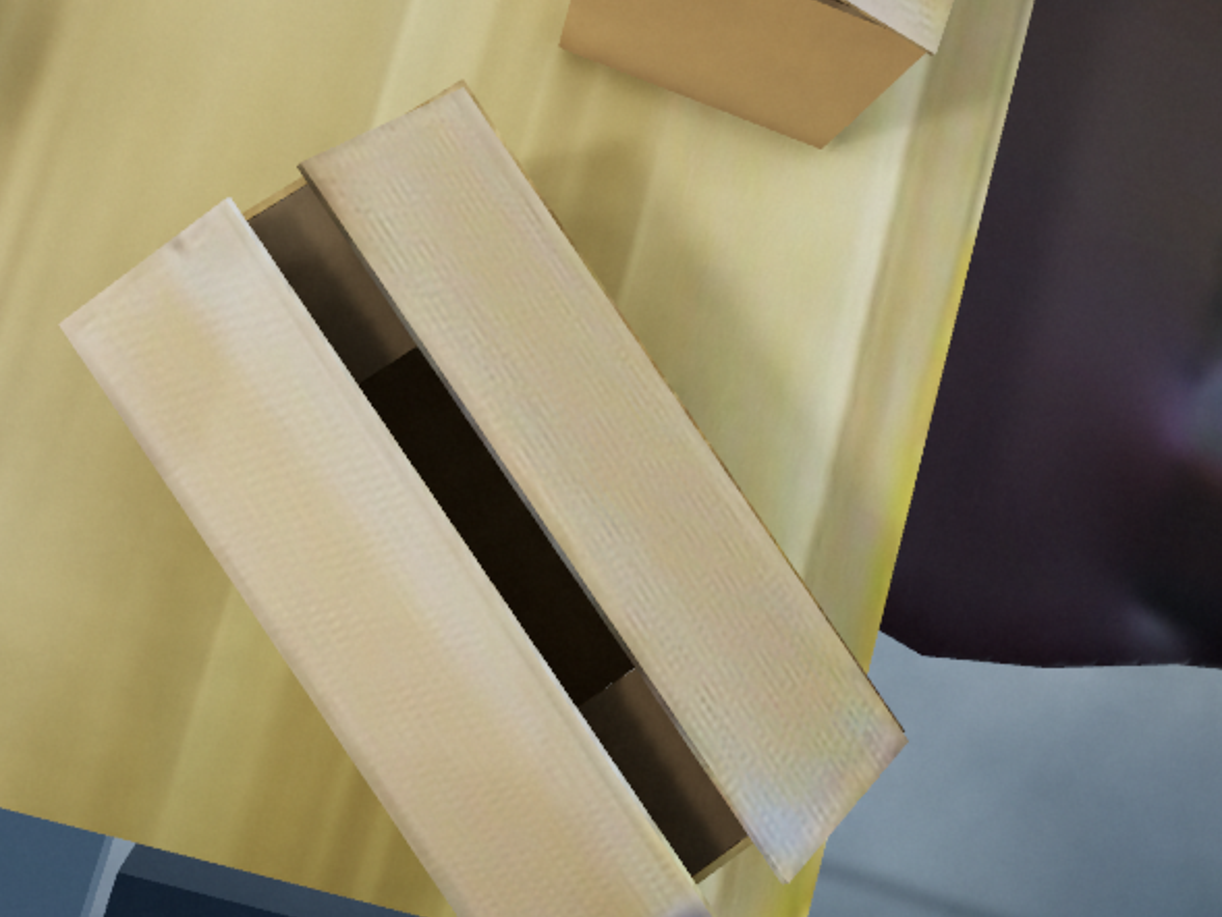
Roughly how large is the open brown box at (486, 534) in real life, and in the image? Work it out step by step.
True size ~ 18.9 cm
Opposite edges: (262, 201), (713, 871)
Size in the image = sqrt((713 - 262)**2 + (871 - 201)**2) = 808 px
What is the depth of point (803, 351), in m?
0.504
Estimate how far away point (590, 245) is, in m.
0.499
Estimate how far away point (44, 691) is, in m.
0.462
